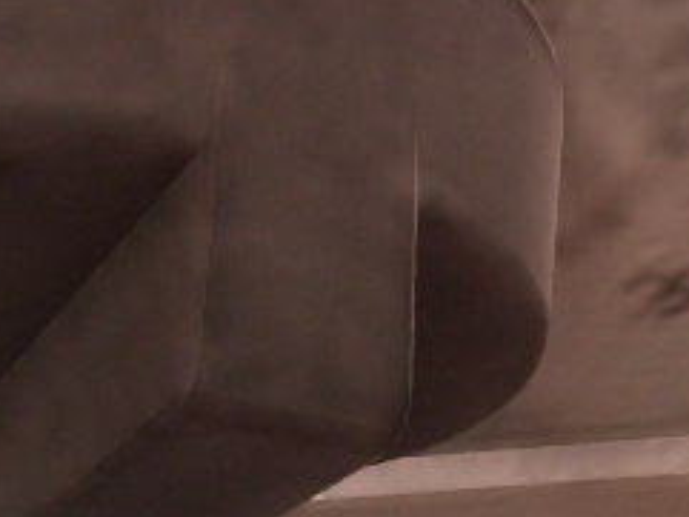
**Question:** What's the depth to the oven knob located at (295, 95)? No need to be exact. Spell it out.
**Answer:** Five centimetres.

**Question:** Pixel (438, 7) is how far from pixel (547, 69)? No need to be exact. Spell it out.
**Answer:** One centimetre.

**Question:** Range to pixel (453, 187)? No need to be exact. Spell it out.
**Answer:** Six centimetres.

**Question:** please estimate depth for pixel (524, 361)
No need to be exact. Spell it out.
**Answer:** Seven centimetres.

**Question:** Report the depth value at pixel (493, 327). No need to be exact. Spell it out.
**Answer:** Six centimetres.

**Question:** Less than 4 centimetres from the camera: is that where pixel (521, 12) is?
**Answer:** No.

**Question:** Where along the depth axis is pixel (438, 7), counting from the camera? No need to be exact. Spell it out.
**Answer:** Six centimetres.

